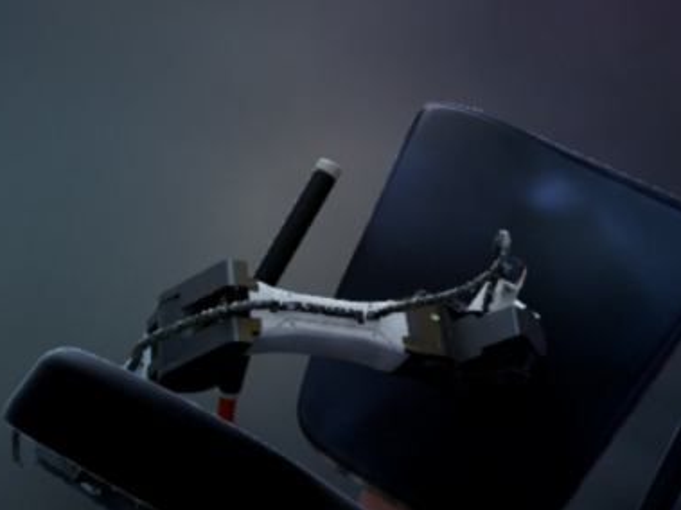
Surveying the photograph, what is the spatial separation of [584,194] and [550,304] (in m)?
0.161

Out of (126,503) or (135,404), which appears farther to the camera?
(126,503)

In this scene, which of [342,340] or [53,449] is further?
[342,340]

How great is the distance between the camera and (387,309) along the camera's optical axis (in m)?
1.053

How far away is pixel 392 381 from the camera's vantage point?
1365 mm

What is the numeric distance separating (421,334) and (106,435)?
501mm

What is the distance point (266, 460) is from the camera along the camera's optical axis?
62.9cm

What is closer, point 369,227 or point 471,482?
point 471,482

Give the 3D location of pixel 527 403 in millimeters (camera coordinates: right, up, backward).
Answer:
(238, -189, -1317)

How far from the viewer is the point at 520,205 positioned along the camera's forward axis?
4.603 ft

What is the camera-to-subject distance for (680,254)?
134.1 centimetres

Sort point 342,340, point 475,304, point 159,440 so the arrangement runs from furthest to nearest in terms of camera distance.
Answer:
point 475,304 > point 342,340 > point 159,440

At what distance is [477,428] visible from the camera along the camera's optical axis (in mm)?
1322

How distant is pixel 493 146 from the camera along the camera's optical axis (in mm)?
1443

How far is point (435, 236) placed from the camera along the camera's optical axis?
141.3 cm

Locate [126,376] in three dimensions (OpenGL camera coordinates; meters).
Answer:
(-0.136, -0.077, -0.661)

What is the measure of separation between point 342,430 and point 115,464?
0.760 meters

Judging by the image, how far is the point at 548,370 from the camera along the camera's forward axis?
1.323 meters

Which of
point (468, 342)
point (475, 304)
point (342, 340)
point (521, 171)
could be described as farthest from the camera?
point (521, 171)

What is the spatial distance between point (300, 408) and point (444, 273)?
0.264 m

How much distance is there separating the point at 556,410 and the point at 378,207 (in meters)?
0.371

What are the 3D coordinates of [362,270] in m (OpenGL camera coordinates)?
(0.030, -0.021, -1.422)

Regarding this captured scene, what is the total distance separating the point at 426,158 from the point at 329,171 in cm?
13.8
